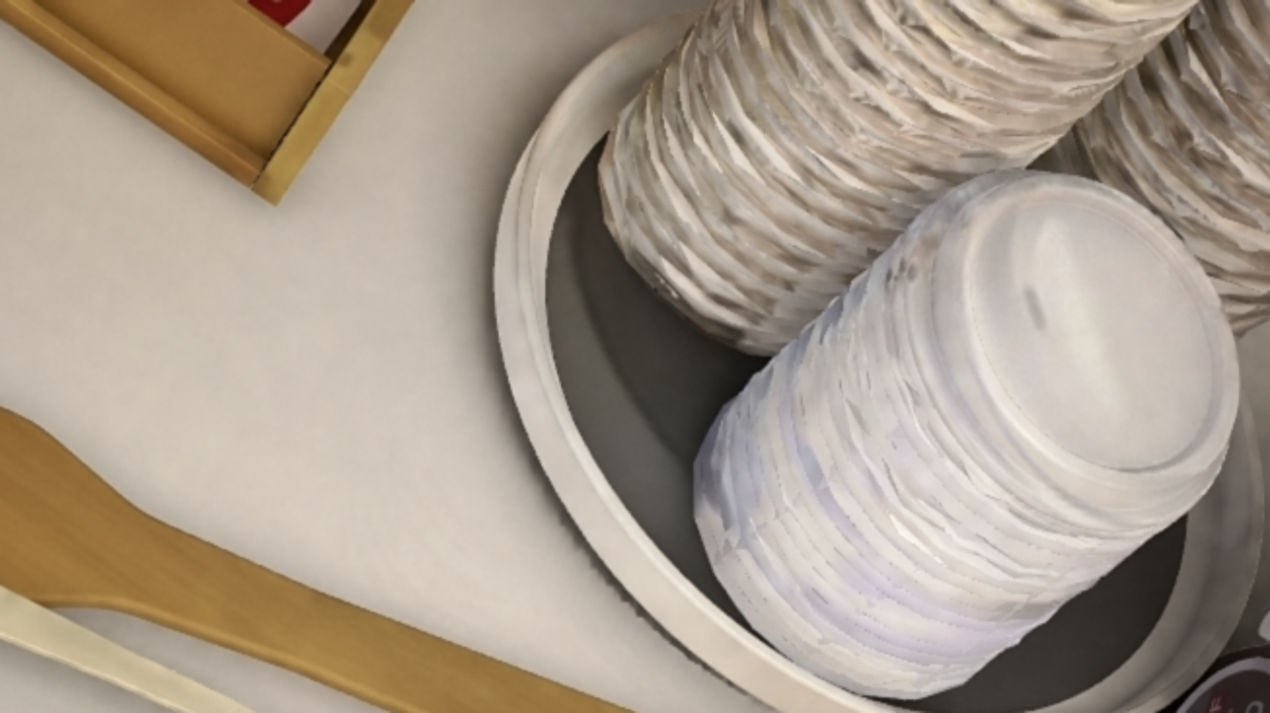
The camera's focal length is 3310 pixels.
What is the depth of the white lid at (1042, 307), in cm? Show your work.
Real size ≈ 9.4 cm
Endpoints: (961, 185), (1181, 515)
Apparent size = √((1181 - 961)² + (515 - 185)²) = 397 px
Distance = focal length × real size / apparent size = 3310 × 9.4 / 397 = 78.4 cm
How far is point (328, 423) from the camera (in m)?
0.825
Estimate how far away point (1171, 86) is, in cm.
81.7
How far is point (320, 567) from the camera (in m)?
0.803
